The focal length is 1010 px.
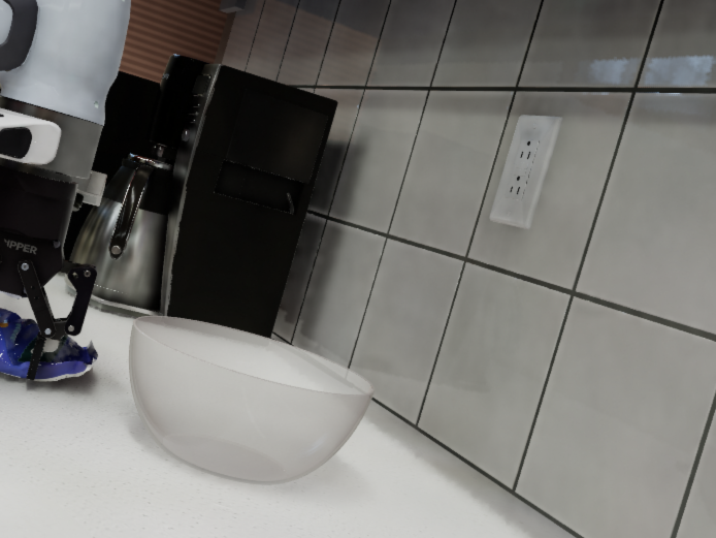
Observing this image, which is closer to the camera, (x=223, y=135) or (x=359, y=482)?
(x=359, y=482)

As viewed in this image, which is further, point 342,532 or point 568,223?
point 568,223

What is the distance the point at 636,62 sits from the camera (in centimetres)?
97.4

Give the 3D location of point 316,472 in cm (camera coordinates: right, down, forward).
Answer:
(-3.5, 17.1, 85.1)

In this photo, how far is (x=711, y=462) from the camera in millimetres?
788

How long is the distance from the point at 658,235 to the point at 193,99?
2.361 ft

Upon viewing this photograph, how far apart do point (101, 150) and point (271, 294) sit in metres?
0.366

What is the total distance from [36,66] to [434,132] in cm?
62.1

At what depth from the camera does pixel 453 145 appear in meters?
1.240

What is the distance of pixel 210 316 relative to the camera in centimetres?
138.0

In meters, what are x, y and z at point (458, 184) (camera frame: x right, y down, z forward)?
(0.120, -0.101, 1.208)

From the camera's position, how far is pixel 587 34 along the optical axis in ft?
3.452

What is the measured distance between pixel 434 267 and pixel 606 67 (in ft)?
1.055

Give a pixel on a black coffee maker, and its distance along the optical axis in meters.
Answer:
(240, 167), 1.375 meters

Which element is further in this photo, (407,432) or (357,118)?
(357,118)

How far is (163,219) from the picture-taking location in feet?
4.522

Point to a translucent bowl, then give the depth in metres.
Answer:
(253, 407), 0.707 metres

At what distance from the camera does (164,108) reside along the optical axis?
1.387m

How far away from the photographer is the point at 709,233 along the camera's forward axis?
33.15 inches
